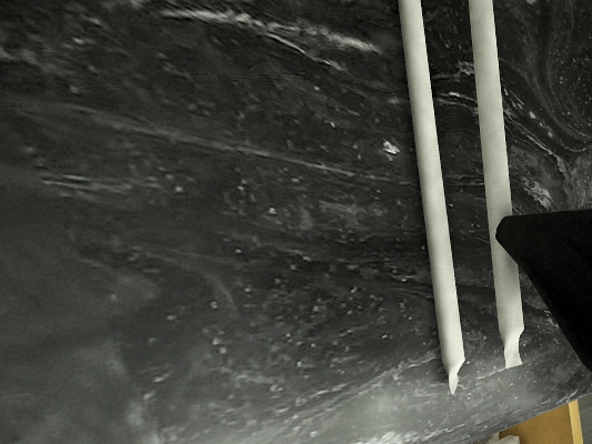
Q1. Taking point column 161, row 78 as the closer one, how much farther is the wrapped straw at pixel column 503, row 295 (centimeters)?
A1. Around 3 cm, I think.

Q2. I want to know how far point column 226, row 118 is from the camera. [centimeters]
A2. About 19 cm.

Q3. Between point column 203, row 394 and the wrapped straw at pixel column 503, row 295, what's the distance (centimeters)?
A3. It's about 14 cm.

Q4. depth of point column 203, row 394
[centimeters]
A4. Estimated at 18 cm.

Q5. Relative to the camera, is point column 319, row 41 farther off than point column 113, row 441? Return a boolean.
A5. True

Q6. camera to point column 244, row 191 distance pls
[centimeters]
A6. Roughly 19 cm from the viewpoint.

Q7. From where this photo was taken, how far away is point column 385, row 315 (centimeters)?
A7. 22 cm or so.

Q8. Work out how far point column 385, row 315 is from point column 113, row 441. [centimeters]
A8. The distance is about 13 cm.

